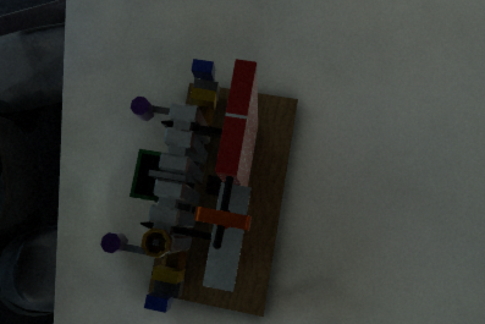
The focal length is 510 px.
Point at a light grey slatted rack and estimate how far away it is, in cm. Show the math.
Pixel: (183, 199)
Endpoints: (163, 255), (195, 105)
Size in the image = √((195 − 163)² + (255 − 105)²) = 153 px
Real size ≈ 12.0 cm
Distance = focal length × real size / size in the image = 510 × 12.0 / 153 = 40.0 cm
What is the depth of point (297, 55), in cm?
55.6
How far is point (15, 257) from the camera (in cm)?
55.8
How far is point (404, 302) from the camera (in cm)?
49.8
